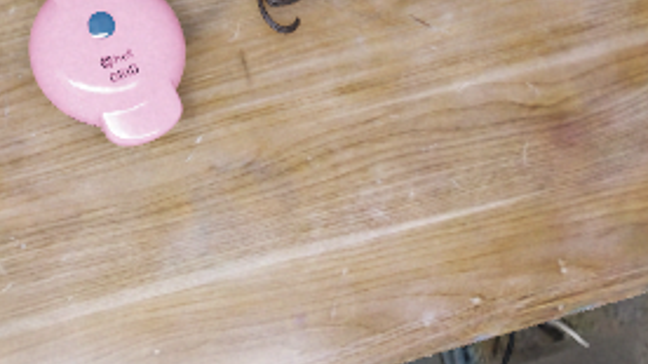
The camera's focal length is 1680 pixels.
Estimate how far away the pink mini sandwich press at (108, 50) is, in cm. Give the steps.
True size ≈ 12.6 cm
Endpoints: (41, 7), (178, 96)
Size in pixels = sqrt((178 - 41)^2 + (96 - 7)^2) = 163 px
Depth = focal length * true size / size in pixels = 1680 * 12.6 / 163 = 129.9 cm
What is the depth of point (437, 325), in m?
1.442
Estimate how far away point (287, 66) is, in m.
1.423
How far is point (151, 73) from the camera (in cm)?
132.1
